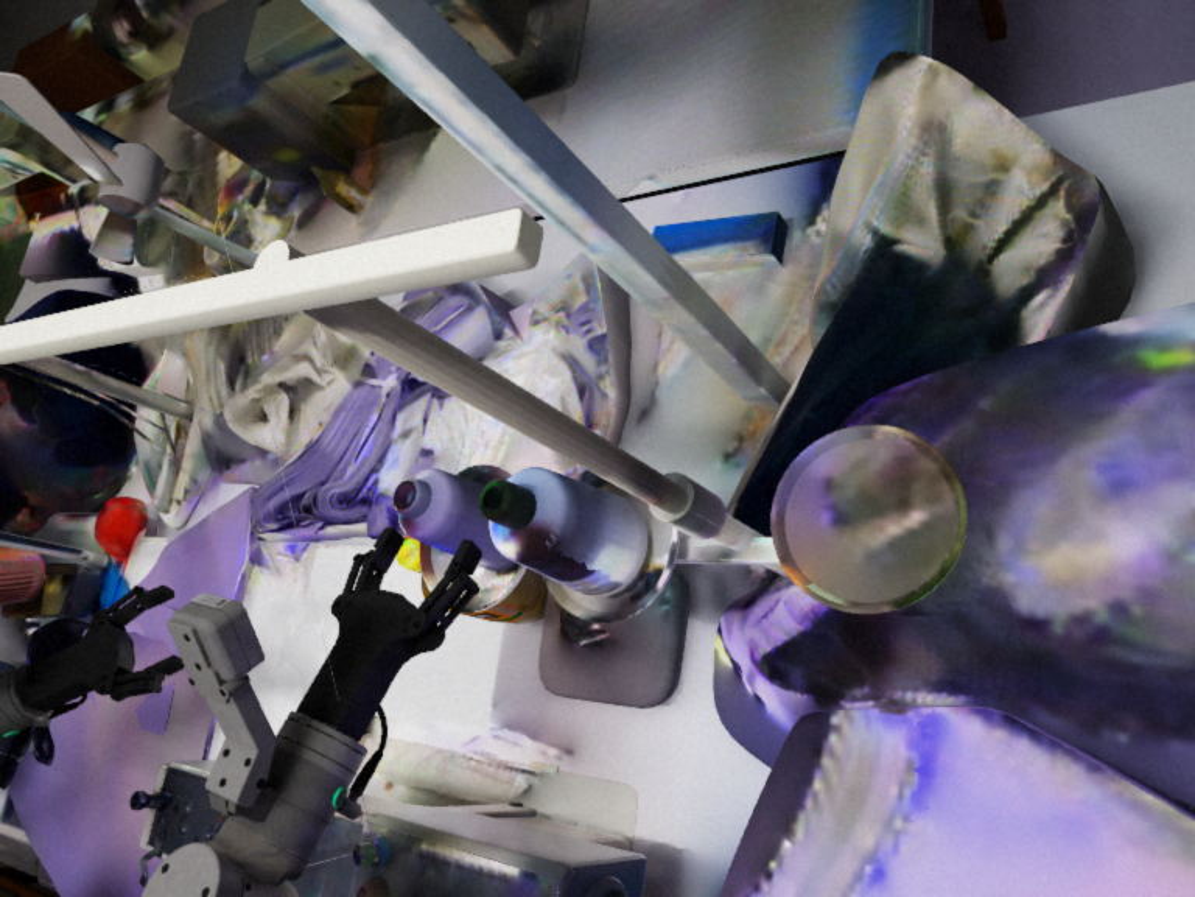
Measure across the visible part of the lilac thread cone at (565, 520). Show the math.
Physical size ≈ 6.8 cm
Endpoints: (540, 574), (583, 482)
Size in the image = √((583 − 540)² + (574 − 482)²) = 102 px
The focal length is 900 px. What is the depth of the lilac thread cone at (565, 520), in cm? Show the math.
Distance from the camera = focal length × physical size ÷ size in the image = 900 × 6.8 ÷ 102 = 60.0 cm
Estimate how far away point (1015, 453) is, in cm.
61.6
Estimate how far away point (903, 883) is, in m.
0.58
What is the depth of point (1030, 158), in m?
0.73
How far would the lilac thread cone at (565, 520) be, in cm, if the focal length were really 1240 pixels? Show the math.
Distance from the camera = focal length × physical size ÷ size in the image = 1240 × 6.8 ÷ 102 = 82.7 cm
